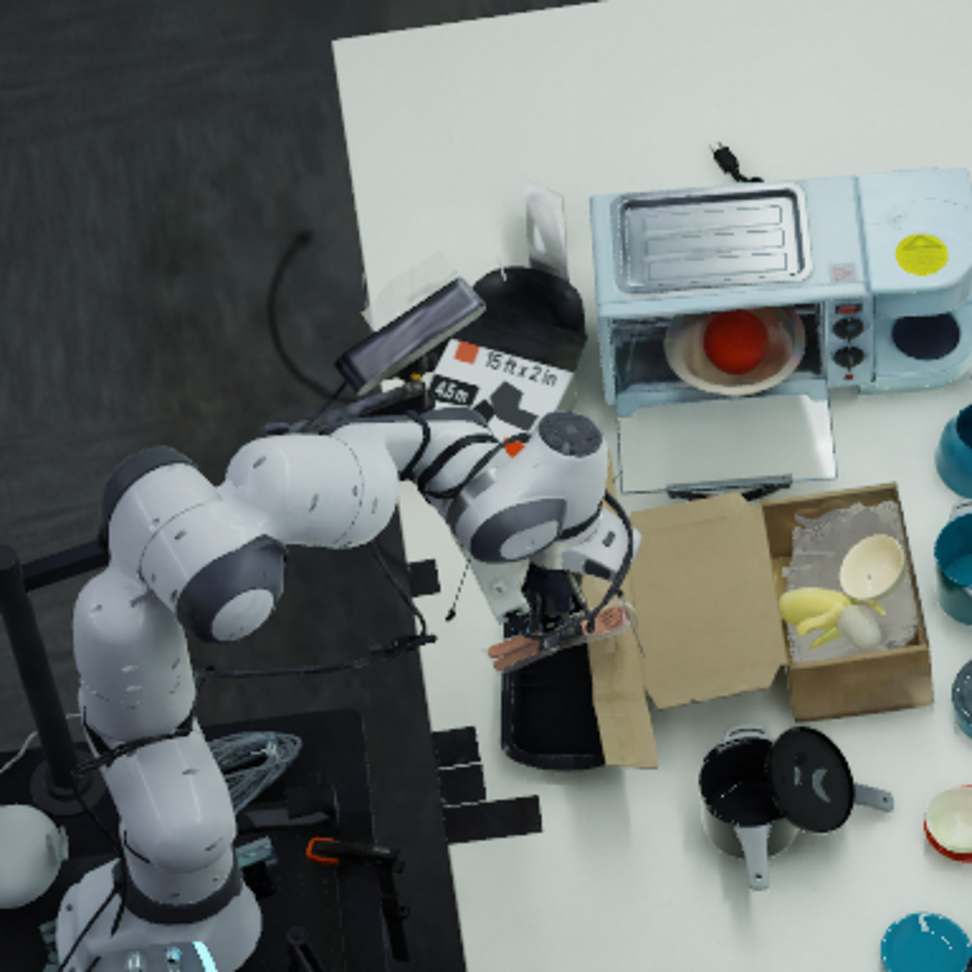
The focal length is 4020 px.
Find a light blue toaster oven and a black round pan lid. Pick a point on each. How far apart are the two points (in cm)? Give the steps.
Light blue toaster oven: pixel (846, 267), depth ≈ 465.7 cm
Black round pan lid: pixel (818, 773), depth ≈ 440.0 cm
Gap in the image plane ≈ 56.9 cm
Depth gap = 465.7 - 440.0 = 25.7 cm
Distance = √(gap in the image plane² + depth gap²) = √(56.9² + 25.7²) = 62.4 cm
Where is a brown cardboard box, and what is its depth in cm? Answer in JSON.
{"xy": [677, 580], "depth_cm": 453.8}
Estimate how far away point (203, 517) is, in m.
3.86
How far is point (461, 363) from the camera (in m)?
4.79
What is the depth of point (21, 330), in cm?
592.0
